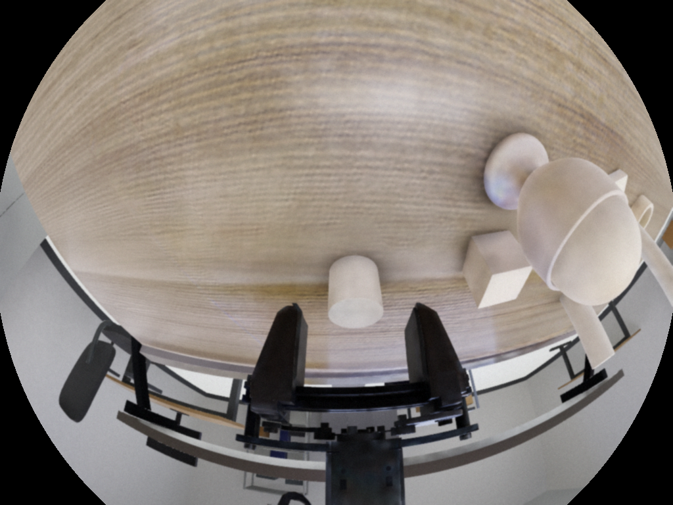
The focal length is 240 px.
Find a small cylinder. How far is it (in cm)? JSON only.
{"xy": [358, 277], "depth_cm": 11.7}
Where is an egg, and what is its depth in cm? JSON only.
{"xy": [588, 260], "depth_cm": 3.9}
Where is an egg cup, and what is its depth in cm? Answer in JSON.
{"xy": [568, 191], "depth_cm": 4.4}
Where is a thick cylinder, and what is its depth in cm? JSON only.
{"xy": [592, 325], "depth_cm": 12.0}
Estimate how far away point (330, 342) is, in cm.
20.3
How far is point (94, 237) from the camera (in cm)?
11.9
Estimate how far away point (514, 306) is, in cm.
17.2
